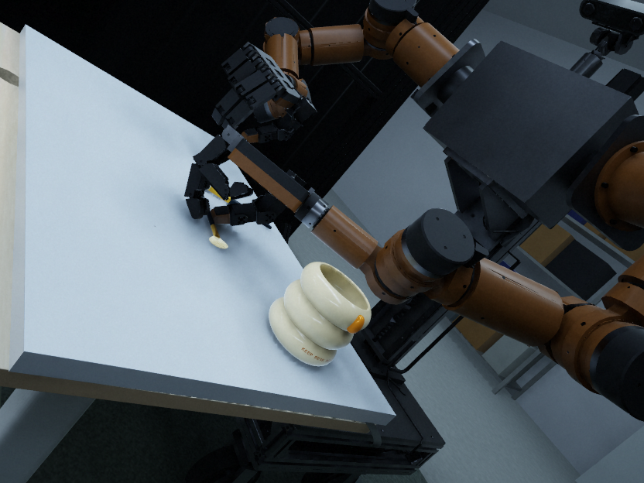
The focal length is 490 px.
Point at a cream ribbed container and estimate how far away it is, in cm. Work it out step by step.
Position in the image: (314, 307)
Edges: (289, 284), (348, 343)
Span in pixels = sqrt((348 - 289)^2 + (343 - 284)^2) = 83 px
Real span ≈ 10.2 cm
Distance from the camera = focal length * real span / span in pixels = 490 * 10.2 / 83 = 60.2 cm
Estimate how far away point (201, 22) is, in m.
1.93
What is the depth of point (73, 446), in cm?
103.7
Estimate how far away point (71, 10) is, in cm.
161.2
